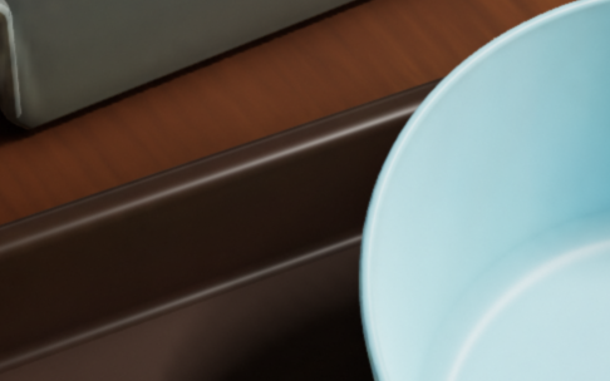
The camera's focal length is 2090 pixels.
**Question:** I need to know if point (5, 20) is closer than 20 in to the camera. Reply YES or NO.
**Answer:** YES

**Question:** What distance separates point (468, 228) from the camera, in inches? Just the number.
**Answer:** 12.5

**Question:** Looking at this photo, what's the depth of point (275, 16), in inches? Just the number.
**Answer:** 14.4

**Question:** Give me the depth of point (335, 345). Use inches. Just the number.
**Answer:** 12.8

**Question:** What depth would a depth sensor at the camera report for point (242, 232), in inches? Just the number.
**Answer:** 13.0

